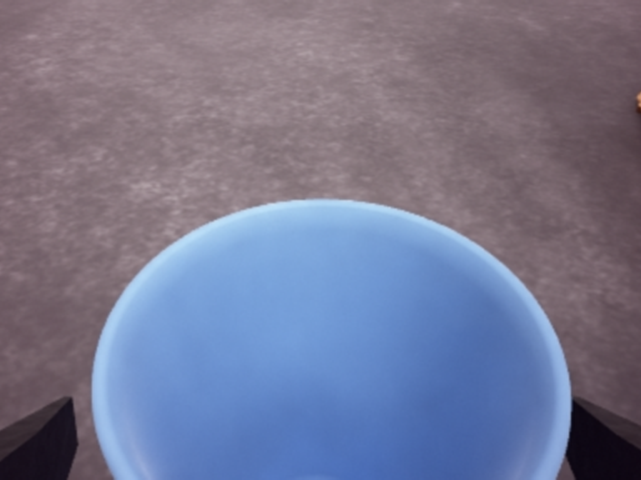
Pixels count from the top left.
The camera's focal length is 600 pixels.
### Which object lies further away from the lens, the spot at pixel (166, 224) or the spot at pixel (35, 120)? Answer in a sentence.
The spot at pixel (35, 120) is deeper.

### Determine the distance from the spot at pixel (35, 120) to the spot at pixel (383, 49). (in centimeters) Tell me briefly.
Estimated: 24.1 cm.

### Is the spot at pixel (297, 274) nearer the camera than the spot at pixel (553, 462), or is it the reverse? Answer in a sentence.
That would be the spot at pixel (553, 462).

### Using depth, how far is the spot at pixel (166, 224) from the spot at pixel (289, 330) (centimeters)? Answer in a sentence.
My estimate is 15.5 cm.

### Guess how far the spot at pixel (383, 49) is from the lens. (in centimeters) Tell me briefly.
Close to 43.6 cm.

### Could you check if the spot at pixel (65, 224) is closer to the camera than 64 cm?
yes

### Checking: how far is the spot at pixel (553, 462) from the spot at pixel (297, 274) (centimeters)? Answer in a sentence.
They're about 6.9 cm apart.

